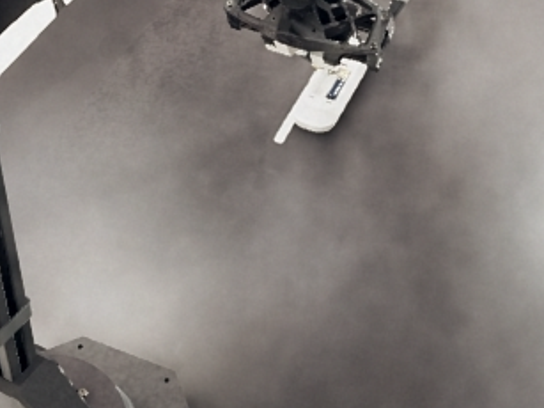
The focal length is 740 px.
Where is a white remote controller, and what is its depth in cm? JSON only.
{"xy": [307, 112], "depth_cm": 79.3}
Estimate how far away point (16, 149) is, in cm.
77.5
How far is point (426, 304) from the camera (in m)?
0.673
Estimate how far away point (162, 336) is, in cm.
64.9
